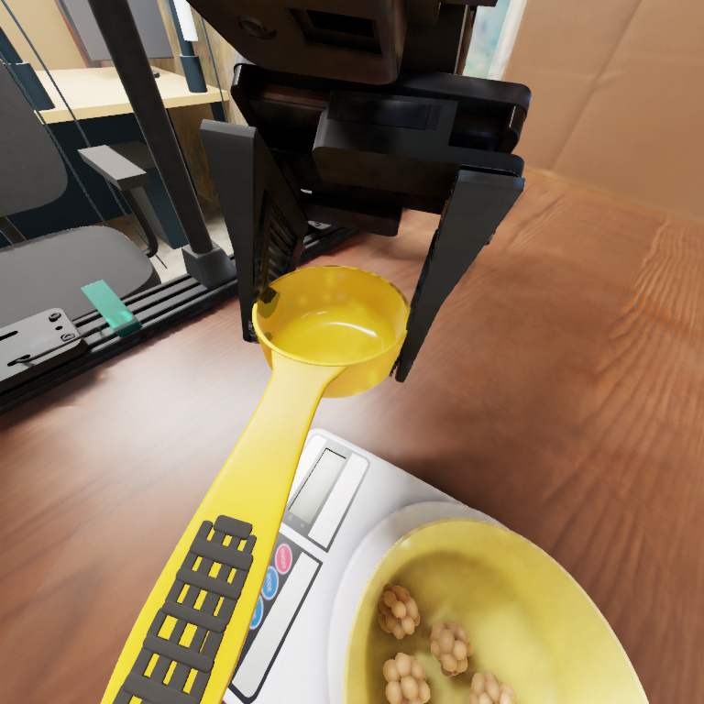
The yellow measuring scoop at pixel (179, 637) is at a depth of 54 mm.
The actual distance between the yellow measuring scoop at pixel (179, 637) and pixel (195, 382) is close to 263 mm.
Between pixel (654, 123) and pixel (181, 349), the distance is 934 mm.
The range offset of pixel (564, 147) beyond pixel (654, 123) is 104 mm.
